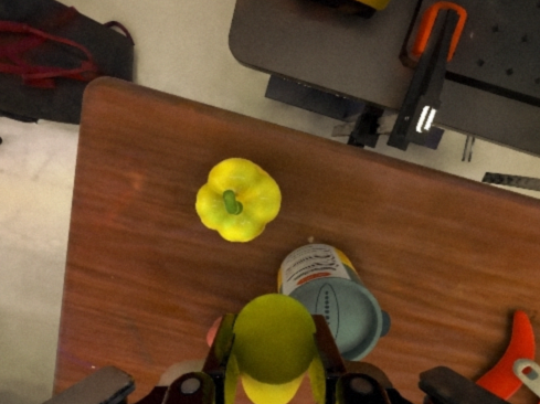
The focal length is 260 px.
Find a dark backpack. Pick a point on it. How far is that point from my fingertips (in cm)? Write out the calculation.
Where the fingertips would meet: pixel (273, 337), depth ≈ 10.8 cm
Dark backpack: pixel (44, 75), depth ≈ 67.7 cm
Forward = object depth − fingertip depth = 67.7 − 10.8 = 56.9 cm
Right of the fingertips ≈ -58.5 cm
Down from the fingertips ≈ -37.2 cm
Total distance = √(forward² + right² + down²) = √(56.9² + (-58.5)² + (-37.2)²) = 89.7 cm
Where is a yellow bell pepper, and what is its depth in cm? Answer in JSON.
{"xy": [234, 205], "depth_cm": 13.1}
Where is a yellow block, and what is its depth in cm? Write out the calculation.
Location: (286, 329)
Opposite edges: (234, 353), (314, 349)
Span in pixels = √((314 − 234)² + (353 − 349)²) = 80 px
Physical span ≈ 2.7 cm
Depth = focal length × physical span ÷ span in pixels = 260 × 2.7 ÷ 80 = 8.8 cm
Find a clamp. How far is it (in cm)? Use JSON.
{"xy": [442, 38], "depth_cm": 19.0}
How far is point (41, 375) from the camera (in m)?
1.175
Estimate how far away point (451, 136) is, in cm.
93.2
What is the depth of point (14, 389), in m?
1.192
